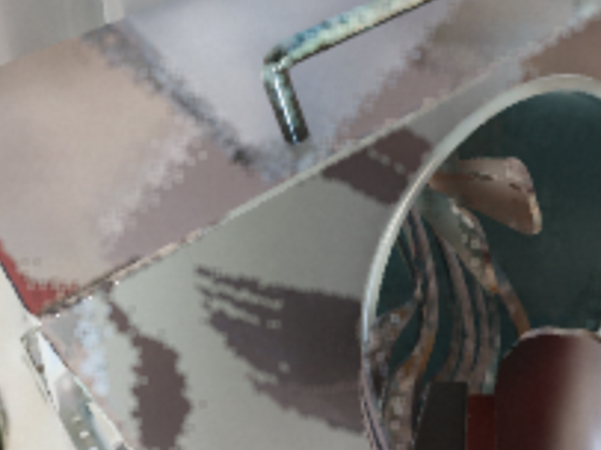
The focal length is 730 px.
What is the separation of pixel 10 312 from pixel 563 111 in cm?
66.2

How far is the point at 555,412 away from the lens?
75 millimetres

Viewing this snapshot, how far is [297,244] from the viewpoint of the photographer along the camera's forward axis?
0.171 metres

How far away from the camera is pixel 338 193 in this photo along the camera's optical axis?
171 mm

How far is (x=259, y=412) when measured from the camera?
0.184 m

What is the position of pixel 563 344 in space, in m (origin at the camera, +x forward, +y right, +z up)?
(0.072, 0.028, -0.012)

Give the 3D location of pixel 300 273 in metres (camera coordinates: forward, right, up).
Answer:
(0.174, 0.002, -0.011)

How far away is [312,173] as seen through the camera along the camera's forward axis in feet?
0.543

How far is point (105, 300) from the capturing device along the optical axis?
0.155 metres

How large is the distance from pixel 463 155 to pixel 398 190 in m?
0.125

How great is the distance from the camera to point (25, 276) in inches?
6.38

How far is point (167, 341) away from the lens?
6.47 inches
